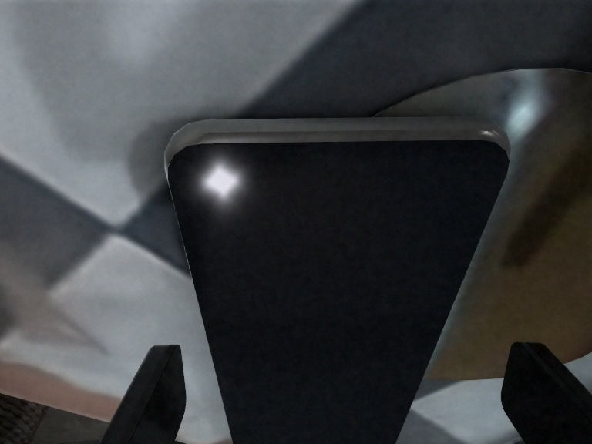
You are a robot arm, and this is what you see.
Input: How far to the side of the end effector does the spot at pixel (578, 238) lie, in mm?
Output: right: 69 mm
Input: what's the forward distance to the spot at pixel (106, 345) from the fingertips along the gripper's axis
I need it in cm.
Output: 1.8 cm
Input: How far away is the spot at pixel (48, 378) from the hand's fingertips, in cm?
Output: 11.8 cm
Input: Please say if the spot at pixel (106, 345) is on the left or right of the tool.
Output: left
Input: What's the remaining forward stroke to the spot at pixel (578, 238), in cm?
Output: 0.5 cm
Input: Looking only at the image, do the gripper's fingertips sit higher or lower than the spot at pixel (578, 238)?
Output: lower
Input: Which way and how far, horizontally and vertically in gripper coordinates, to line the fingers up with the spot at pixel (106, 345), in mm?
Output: left: 82 mm / down: 15 mm
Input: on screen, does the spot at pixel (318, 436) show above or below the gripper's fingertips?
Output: below
